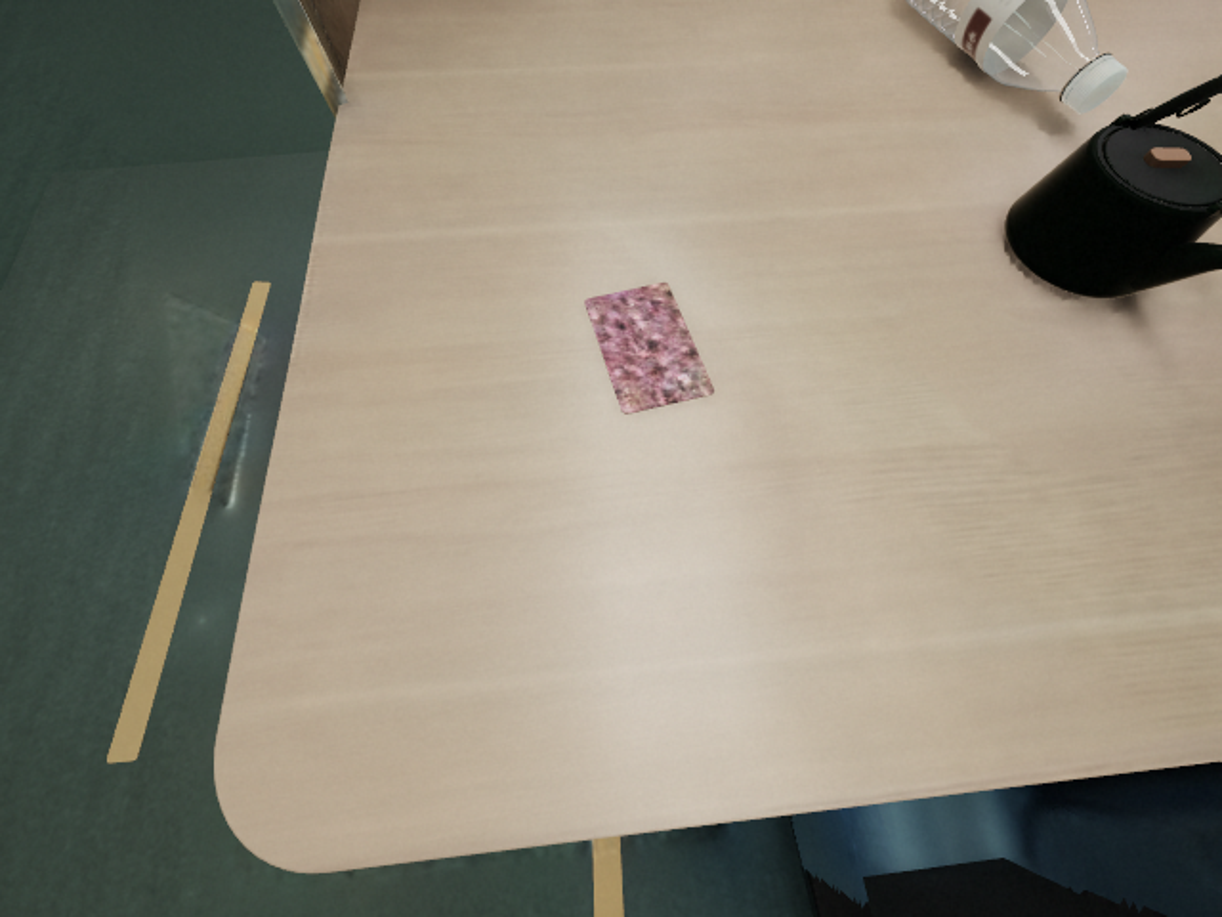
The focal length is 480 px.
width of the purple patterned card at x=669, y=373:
54 mm
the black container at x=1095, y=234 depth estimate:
282 mm
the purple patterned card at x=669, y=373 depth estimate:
281 mm
